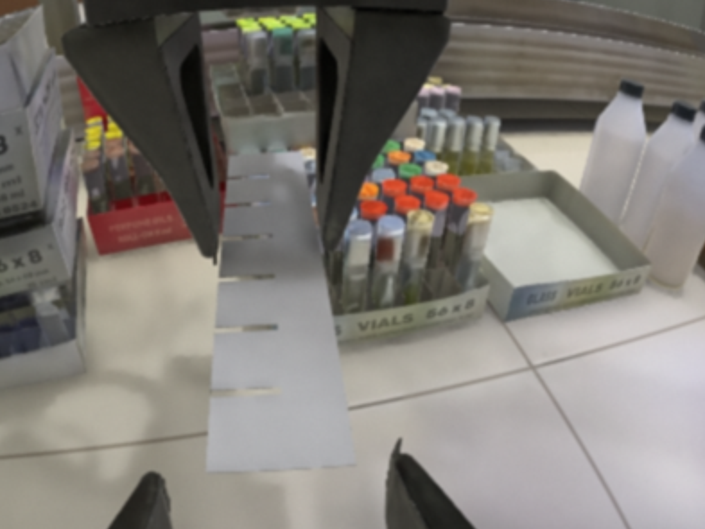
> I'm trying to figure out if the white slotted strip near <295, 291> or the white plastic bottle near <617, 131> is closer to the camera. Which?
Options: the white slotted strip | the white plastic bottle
the white slotted strip
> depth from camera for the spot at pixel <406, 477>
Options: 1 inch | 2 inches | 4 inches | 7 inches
4 inches
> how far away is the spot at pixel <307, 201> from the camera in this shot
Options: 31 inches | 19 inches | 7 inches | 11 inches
7 inches
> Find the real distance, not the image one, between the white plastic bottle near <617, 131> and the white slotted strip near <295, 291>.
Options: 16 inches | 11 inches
16 inches
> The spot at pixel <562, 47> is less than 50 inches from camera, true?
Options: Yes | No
Yes
